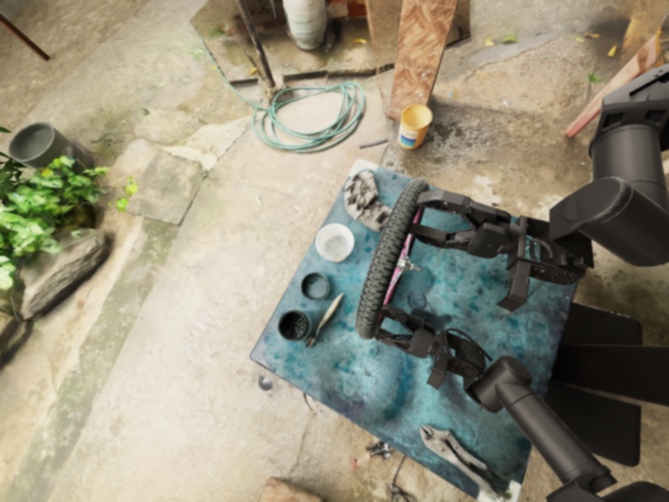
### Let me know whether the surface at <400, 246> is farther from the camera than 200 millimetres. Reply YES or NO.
YES

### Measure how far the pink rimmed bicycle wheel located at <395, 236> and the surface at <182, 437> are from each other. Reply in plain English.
Measured in 3D, the distance from the pink rimmed bicycle wheel located at <395, 236> to the surface at <182, 437> is 1639 millimetres.

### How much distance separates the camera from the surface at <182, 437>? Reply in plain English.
The surface at <182, 437> sits 1385 millimetres from the camera.

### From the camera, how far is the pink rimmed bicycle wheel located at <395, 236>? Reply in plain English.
Looking through the camera, the pink rimmed bicycle wheel located at <395, 236> is about 461 millimetres away.

